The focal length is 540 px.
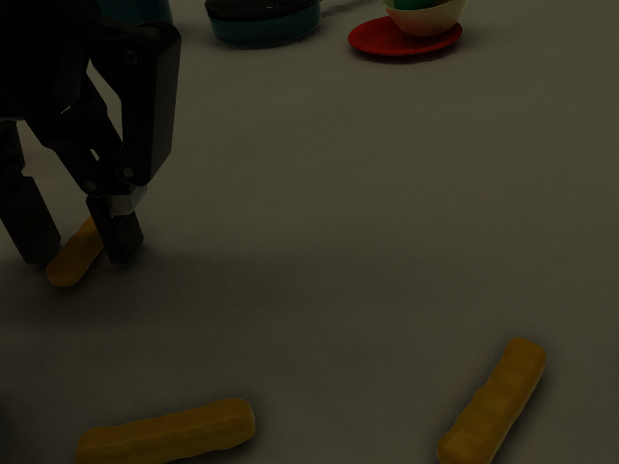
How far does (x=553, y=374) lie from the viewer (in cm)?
17.6

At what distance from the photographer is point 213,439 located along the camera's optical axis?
0.163 metres

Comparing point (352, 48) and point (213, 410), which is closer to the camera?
point (213, 410)

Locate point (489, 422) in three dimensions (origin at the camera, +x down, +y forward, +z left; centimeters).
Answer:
(5.5, 15.1, -5.2)

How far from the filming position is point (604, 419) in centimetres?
16.0

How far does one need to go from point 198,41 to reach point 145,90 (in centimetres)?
38.4

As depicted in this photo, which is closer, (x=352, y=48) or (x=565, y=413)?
(x=565, y=413)

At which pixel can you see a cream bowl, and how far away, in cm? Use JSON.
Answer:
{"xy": [438, 18], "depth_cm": 43.7}

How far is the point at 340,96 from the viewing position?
390mm

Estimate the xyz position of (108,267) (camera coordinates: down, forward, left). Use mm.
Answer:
(16, 256, 94)

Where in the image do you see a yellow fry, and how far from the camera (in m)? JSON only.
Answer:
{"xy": [78, 251], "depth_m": 0.248}

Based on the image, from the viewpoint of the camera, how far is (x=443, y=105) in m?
0.358

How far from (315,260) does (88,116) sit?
0.110 metres

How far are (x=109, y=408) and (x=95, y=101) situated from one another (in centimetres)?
12.2

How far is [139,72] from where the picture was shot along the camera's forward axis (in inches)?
7.48

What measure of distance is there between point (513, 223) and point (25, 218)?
0.731ft

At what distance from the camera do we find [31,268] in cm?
26.3

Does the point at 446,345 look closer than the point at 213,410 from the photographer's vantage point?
No

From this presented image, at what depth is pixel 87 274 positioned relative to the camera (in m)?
0.253
